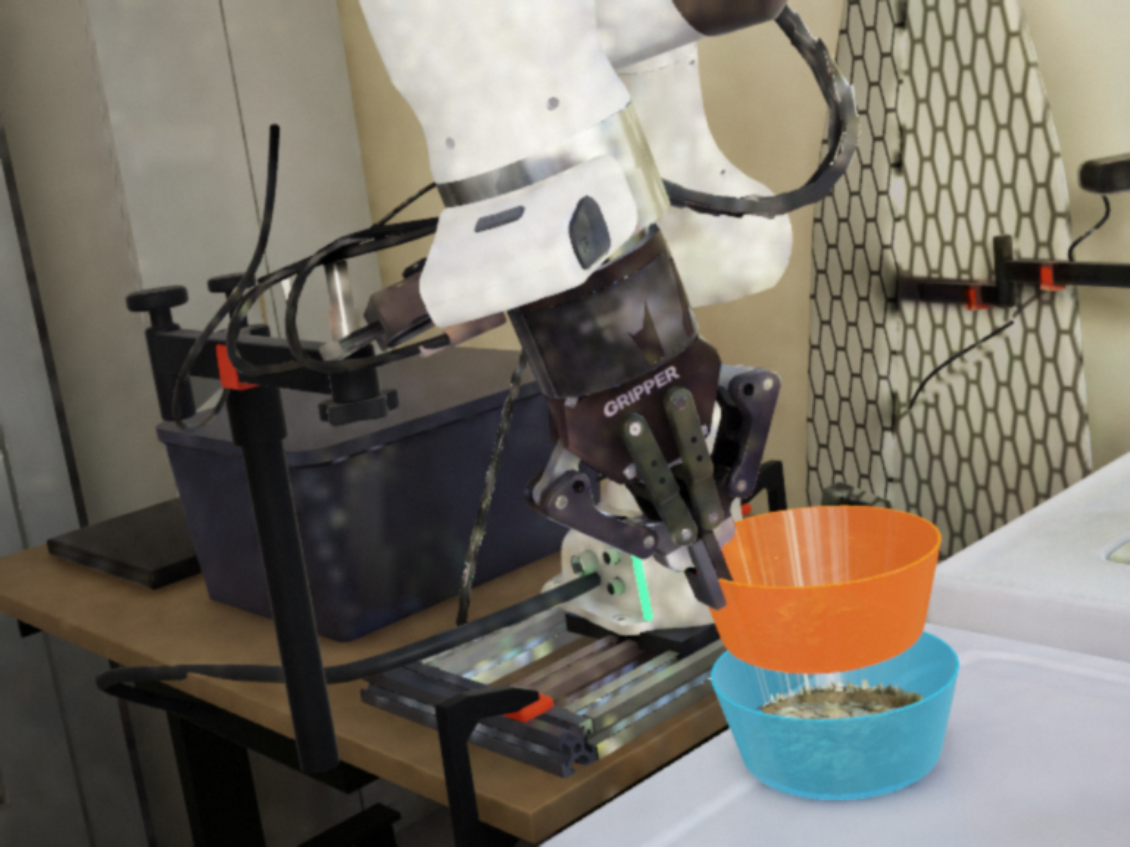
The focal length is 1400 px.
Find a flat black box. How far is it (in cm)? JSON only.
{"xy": [153, 543], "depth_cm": 182.9}
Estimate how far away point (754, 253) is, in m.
1.204
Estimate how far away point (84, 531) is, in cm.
192.8
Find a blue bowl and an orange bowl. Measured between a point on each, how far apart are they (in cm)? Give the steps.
Blue bowl: pixel (799, 747), depth ≈ 63.4 cm
Orange bowl: pixel (824, 591), depth ≈ 60.9 cm
Offset in the image plane ≈ 7.4 cm
Depth offset = 63.4 - 60.9 = 2.5 cm
Distance = sqrt(offset in the image plane^2 + depth offset^2) = sqrt(7.4^2 + 2.5^2) = 7.8 cm
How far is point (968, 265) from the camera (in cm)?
156.3
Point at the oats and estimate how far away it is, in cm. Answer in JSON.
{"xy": [840, 696], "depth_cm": 73.1}
